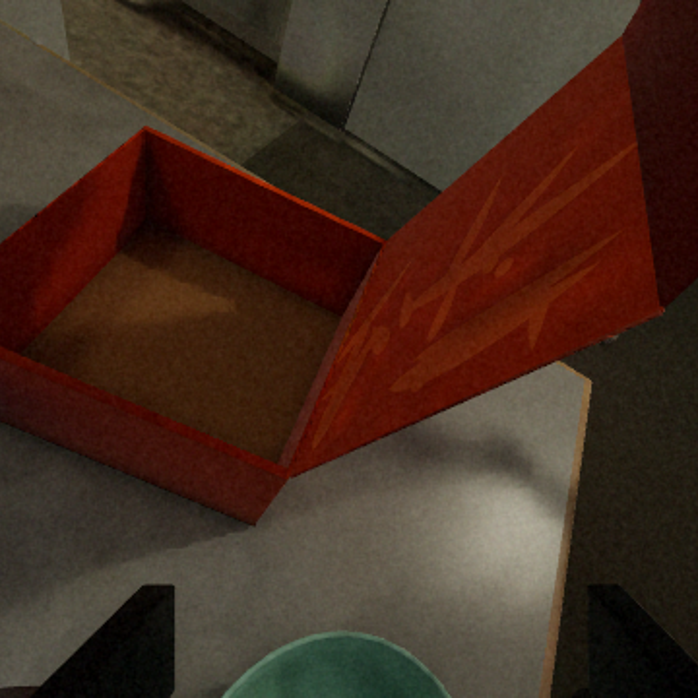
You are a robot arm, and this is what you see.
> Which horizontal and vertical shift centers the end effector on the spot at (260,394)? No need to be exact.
The end effector points straight at the spot at (260,394) after shifting 4 in to the left and 1 in up.
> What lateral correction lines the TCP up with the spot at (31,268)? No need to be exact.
The left-right offset of the spot at (31,268) with respect to the end effector is 9 in to the left.
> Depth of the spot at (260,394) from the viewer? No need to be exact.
From where the picture was taken, the spot at (260,394) is about 16 in away.
